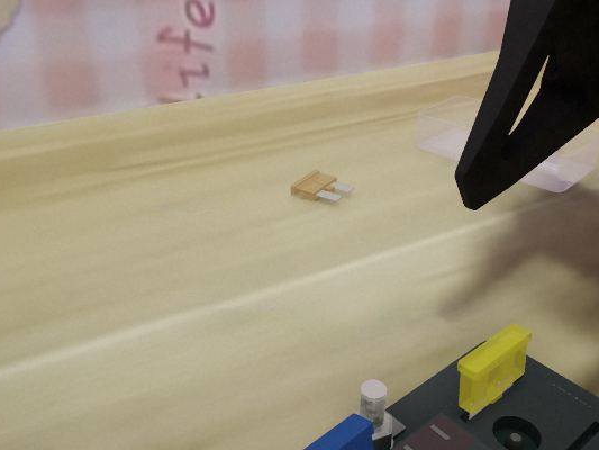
Camera-to-amber fuse near 309,188 range? Give it in centimeters.
=> 23.4
What's the camera depth reading for the spot at 598,232? Give it in centimeters.
=> 21.2
What depth does the camera see the yellow fuse near 489,375 at? Give it in centimeters.
=> 11.3
camera to the spot at 390,408 distance pls
Give it in centimeters.
=> 13.4
Which is the more distant of the spot at 537,48 and the spot at 438,208?
=> spot at 438,208
How far would I have to move to get from the spot at 107,345 to the amber fuse near 309,188 in a straight line? Give it in centimeters.
=> 10.1
